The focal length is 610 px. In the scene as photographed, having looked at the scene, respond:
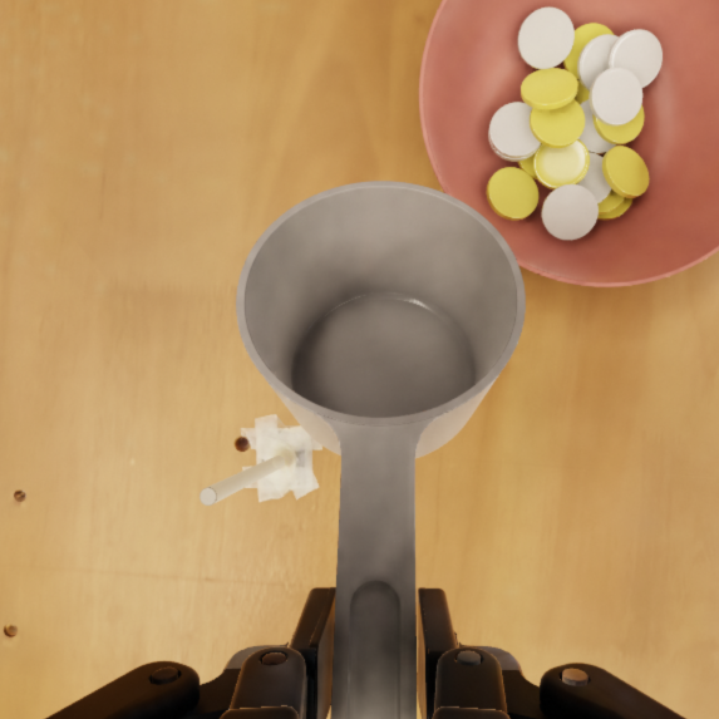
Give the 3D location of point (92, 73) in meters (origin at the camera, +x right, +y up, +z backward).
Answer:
(-0.146, 0.157, -0.341)

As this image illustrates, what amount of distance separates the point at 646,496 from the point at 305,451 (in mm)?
196

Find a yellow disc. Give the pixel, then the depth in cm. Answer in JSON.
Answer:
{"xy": [540, 89], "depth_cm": 31.1}

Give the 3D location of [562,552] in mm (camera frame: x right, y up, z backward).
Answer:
(117, -111, -346)

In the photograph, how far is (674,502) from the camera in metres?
0.340

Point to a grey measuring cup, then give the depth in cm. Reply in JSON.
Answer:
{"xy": [419, 284], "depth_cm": 23.6}

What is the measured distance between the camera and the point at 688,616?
345mm

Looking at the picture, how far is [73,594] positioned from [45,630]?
0.027 m

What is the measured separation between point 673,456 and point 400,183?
24.3 centimetres

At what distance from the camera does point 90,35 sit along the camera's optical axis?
1.115 ft

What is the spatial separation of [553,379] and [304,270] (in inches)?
7.19

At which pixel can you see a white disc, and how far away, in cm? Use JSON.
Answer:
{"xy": [577, 202], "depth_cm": 31.2}

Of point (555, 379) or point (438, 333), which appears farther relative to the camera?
point (555, 379)

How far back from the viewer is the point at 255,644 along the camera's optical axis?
0.362 metres

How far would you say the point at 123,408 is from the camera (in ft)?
1.166

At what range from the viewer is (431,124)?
0.953 ft

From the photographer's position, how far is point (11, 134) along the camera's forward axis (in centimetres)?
34.7

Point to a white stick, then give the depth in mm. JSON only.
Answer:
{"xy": [269, 467], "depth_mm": 321}

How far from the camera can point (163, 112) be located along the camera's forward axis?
34.1cm

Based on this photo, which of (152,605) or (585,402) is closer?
(585,402)

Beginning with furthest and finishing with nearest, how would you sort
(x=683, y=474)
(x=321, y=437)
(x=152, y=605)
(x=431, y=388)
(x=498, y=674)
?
(x=152, y=605) → (x=683, y=474) → (x=431, y=388) → (x=321, y=437) → (x=498, y=674)
